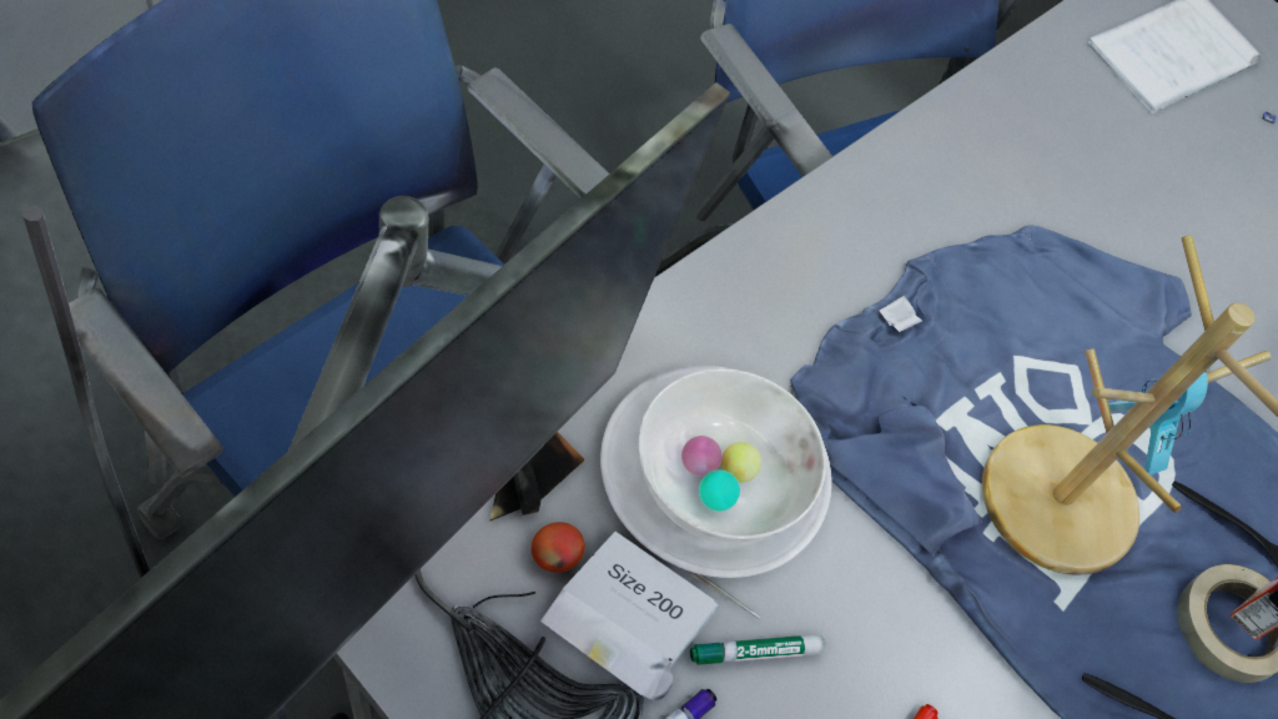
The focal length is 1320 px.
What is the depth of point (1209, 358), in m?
1.090
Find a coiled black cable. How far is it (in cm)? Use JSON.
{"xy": [481, 634], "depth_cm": 117.0}
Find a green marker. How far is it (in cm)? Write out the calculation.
Position in the image: (795, 647)
Edges: (722, 652), (826, 643)
Size in the image = sqrt((826 - 722)**2 + (652 - 643)**2) = 104 px
True size ~ 9.8 cm
Distance = focal length * true size / size in the image = 1320 * 9.8 / 104 = 124.4 cm
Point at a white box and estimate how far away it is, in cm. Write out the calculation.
Position in the image: (652, 623)
Edges: (574, 575), (683, 651)
Size in the image = sqrt((683 - 574)**2 + (651 - 575)**2) = 133 px
True size ~ 11.9 cm
Distance = focal length * true size / size in the image = 1320 * 11.9 / 133 = 118.1 cm
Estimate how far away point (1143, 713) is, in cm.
123.9
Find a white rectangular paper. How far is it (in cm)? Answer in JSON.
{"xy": [1191, 55], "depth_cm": 173.3}
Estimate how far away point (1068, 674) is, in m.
1.246
